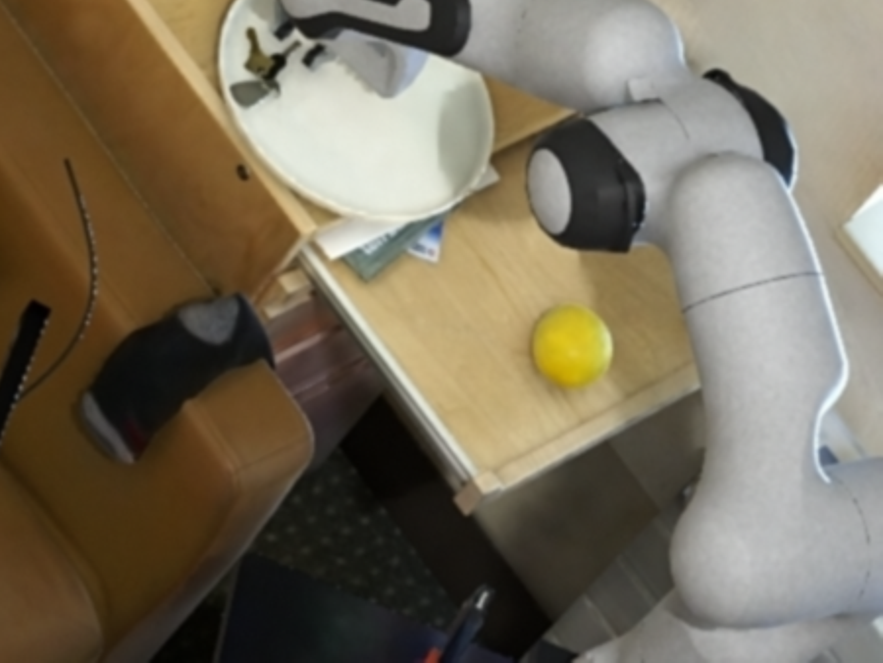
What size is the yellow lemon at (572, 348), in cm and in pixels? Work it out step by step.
True size ≈ 7.3 cm
Edge pixels: (572, 304), (572, 387)
Size in pixels = 387 − 304 = 83 px
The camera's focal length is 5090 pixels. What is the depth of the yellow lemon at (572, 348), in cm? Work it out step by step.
Distance from the camera = focal length × true size ÷ size in pixels = 5090 × 7.3 ÷ 83 = 447.7 cm
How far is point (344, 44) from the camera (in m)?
4.43
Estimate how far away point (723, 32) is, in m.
4.66
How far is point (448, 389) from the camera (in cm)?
441.7
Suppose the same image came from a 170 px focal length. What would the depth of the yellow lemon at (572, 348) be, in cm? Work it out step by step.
Distance from the camera = focal length × true size ÷ size in pixels = 170 × 7.3 ÷ 83 = 15.0 cm
